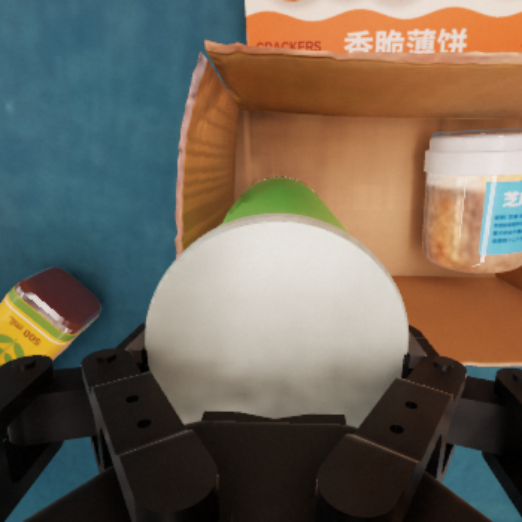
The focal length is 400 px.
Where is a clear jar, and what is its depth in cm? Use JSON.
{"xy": [476, 209], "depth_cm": 25.3}
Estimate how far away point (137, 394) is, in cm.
8.2
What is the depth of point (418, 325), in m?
0.25
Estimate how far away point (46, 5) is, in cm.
28.7
